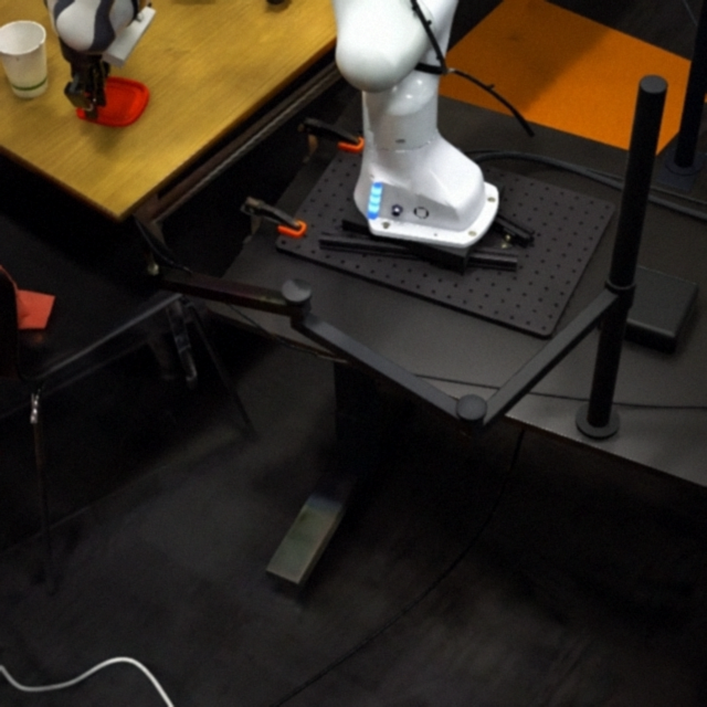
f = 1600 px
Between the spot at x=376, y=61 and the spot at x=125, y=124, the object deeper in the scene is the spot at x=125, y=124.
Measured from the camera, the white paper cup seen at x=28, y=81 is 273 centimeters away.
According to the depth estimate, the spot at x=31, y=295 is 281 centimeters from the camera.
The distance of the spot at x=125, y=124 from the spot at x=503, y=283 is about 73 centimeters.
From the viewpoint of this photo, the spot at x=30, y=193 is 296 centimeters away.
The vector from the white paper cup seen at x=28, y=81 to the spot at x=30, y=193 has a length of 29 centimeters.
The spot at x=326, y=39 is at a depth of 285 centimeters.
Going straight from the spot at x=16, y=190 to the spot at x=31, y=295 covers 25 centimeters.
